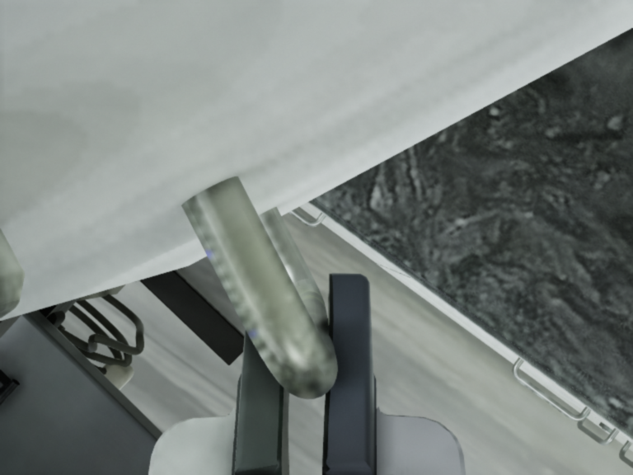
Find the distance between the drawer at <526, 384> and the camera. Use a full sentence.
In camera coordinates, the drawer at <526, 384> has a depth of 846 mm.
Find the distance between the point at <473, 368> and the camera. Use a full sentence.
In camera coordinates, the point at <473, 368> has a depth of 1594 mm.
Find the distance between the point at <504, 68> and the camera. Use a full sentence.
In camera coordinates, the point at <504, 68> has a depth of 136 mm.
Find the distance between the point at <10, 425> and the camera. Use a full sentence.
In camera coordinates, the point at <10, 425> has a depth of 536 mm.
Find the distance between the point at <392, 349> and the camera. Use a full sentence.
In camera coordinates, the point at <392, 349> has a depth of 1593 mm.
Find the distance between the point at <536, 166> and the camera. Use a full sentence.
In camera coordinates, the point at <536, 166> has a depth of 717 mm.
